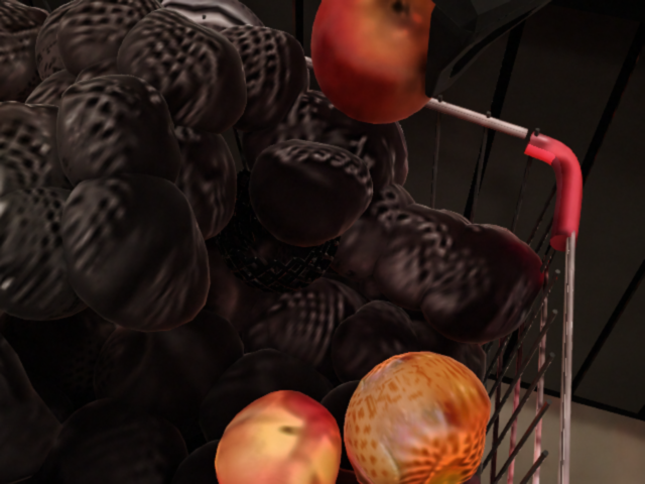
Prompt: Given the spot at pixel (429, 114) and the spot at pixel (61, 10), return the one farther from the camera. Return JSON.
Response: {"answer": "spot at pixel (429, 114)"}

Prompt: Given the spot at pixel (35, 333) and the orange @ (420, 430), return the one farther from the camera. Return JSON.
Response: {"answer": "spot at pixel (35, 333)"}

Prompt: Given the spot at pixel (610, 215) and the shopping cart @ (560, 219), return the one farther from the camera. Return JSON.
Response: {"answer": "spot at pixel (610, 215)"}

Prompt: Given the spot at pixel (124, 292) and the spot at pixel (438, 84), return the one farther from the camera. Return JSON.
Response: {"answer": "spot at pixel (124, 292)"}

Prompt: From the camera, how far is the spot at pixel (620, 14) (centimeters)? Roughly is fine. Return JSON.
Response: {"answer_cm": 55}

